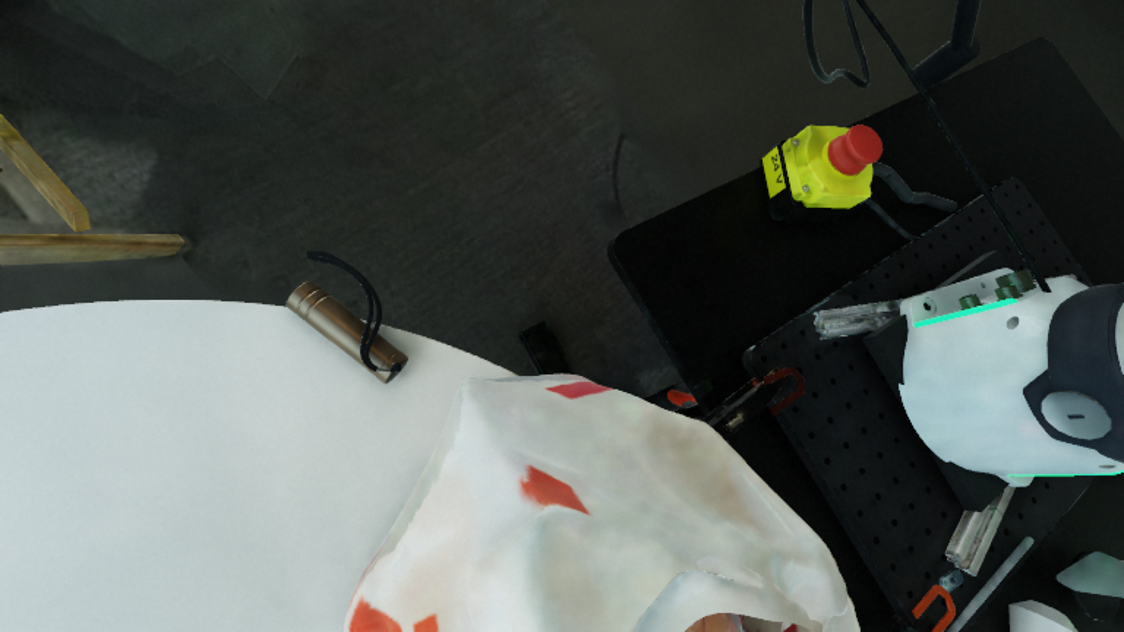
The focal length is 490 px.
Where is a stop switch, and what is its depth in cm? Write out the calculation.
Position in the image: (795, 186)
Edges: (820, 125), (823, 220)
Apparent size = sqrt((823 - 820)^2 + (220 - 125)^2) = 95 px
True size ≈ 9.3 cm
Depth = focal length * true size / apparent size = 490 * 9.3 / 95 = 48.0 cm
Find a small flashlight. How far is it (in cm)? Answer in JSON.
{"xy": [384, 356], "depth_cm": 34.3}
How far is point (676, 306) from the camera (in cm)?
44.3
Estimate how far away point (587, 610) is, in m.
0.170
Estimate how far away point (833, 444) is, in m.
0.420
